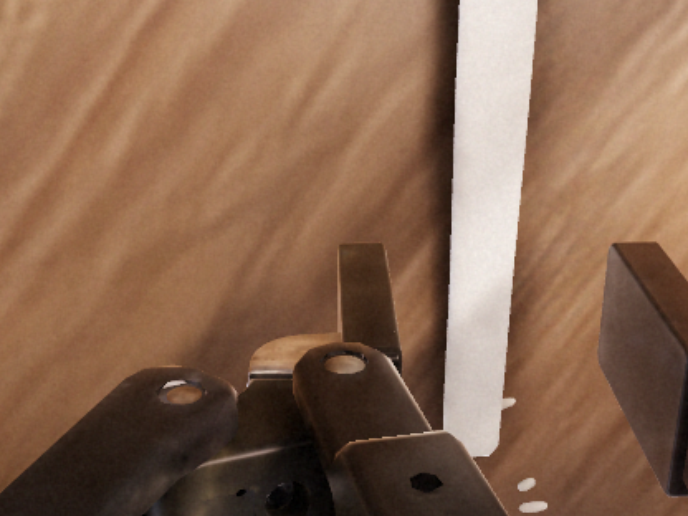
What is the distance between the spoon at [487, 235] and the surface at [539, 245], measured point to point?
14mm
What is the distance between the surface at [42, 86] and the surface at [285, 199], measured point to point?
48mm
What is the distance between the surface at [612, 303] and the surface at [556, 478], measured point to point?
60mm
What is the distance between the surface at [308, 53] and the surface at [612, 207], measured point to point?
61mm
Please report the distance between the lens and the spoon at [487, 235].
192mm
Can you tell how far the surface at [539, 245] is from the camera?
200mm
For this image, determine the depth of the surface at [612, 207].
198mm
